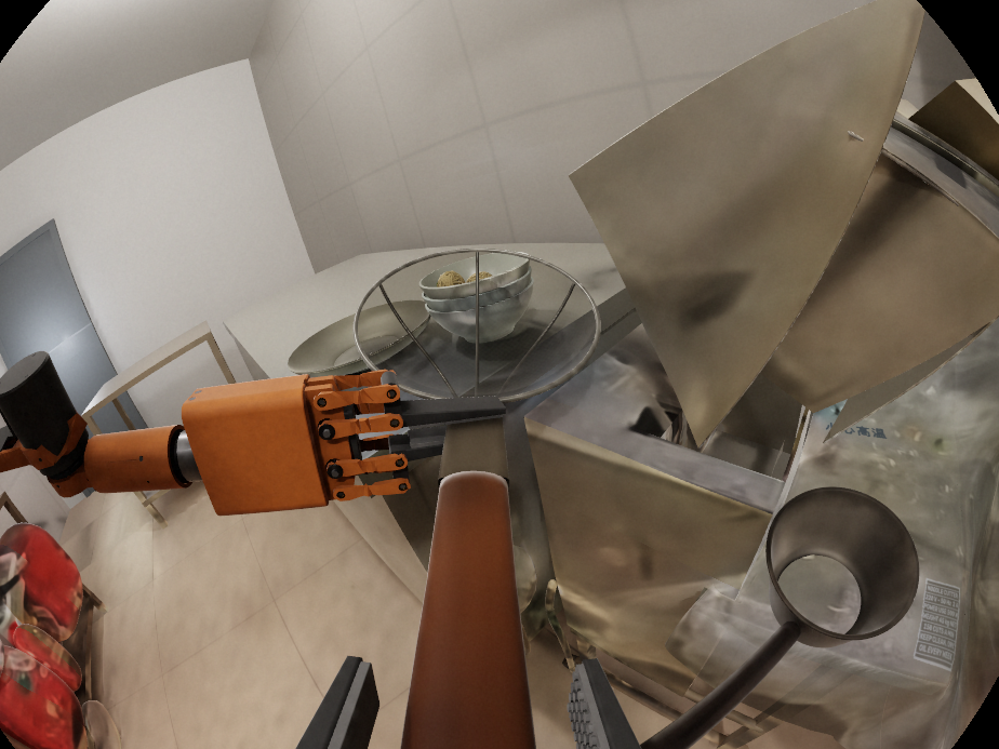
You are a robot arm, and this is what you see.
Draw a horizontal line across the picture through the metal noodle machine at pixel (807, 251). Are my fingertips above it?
no
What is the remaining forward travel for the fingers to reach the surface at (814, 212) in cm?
about 8.2 cm
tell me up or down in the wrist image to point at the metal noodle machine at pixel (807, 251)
up
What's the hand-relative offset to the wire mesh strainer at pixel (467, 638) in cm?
0.2 cm left; 0.8 cm up; 1.1 cm forward
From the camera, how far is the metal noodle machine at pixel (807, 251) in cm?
about 17.8 cm
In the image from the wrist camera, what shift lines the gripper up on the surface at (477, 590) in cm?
0.1 cm right; 1.4 cm up
